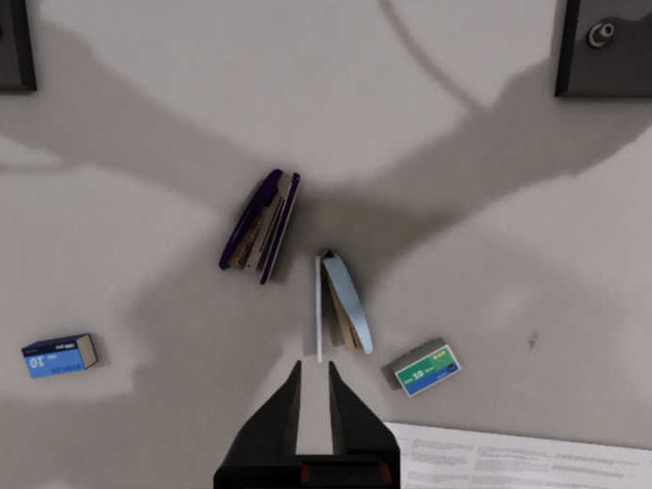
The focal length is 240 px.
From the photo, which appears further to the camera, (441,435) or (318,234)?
(441,435)

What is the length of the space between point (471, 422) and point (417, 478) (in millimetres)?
78

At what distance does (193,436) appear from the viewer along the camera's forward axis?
0.754 feet

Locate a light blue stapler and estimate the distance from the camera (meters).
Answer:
(340, 287), 0.197 meters

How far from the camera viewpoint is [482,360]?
0.761ft

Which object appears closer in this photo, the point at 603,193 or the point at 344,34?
the point at 344,34

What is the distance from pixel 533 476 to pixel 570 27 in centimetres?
39.7

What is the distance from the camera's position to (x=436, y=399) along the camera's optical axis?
23.5 cm

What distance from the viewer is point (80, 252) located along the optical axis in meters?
0.20

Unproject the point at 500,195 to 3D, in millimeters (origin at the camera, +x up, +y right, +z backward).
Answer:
(41, 147, -213)

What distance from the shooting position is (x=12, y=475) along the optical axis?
0.23 m

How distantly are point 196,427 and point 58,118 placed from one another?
298 mm

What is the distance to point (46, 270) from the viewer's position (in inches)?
8.03

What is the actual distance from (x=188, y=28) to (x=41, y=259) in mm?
232

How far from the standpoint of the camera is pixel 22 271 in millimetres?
203

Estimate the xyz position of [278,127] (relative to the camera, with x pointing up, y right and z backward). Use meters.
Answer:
(0.096, -0.040, -0.198)

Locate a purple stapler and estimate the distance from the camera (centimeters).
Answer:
[272,195], 18.8 centimeters

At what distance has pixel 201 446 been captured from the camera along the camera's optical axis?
0.760 feet

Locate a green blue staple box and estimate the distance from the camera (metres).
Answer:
[413, 372], 0.215 metres

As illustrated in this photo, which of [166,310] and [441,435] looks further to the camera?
[441,435]
